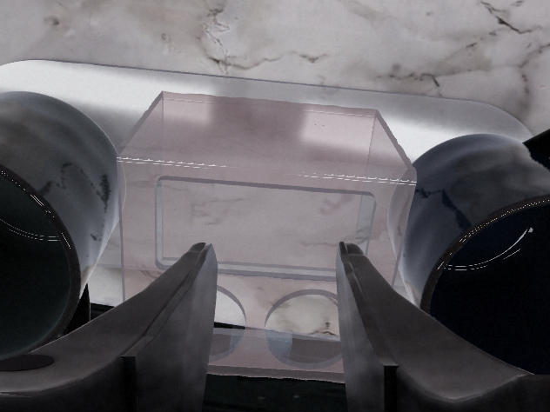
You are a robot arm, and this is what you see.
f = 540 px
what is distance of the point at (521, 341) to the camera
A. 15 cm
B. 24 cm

B

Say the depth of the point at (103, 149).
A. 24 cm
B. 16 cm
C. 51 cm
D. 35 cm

A

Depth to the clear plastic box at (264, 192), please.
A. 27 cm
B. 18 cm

A

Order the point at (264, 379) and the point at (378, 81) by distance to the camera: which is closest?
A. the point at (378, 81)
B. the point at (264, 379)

A

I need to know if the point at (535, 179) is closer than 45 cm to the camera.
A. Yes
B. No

A

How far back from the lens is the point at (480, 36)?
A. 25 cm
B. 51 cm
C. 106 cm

A

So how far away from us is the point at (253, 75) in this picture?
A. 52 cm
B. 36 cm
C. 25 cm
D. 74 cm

C

